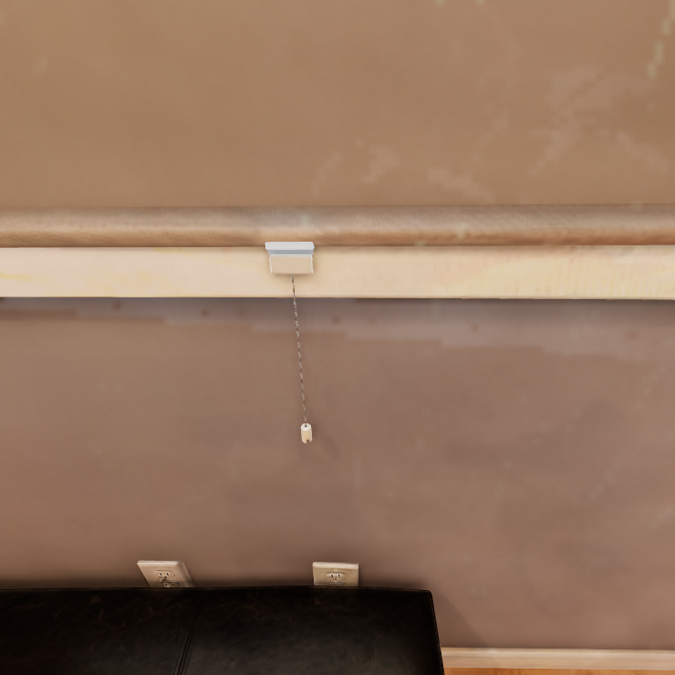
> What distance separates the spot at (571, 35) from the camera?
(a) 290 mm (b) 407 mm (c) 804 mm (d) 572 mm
(a) 290 mm
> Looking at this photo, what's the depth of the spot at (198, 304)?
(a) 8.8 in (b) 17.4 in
(b) 17.4 in
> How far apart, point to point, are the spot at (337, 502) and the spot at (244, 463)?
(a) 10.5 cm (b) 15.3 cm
(b) 15.3 cm
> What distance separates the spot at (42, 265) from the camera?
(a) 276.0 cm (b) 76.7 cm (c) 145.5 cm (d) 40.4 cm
(d) 40.4 cm
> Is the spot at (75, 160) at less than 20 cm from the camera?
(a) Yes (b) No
(b) No
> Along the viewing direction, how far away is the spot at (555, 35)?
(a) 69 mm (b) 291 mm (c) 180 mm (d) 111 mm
(b) 291 mm
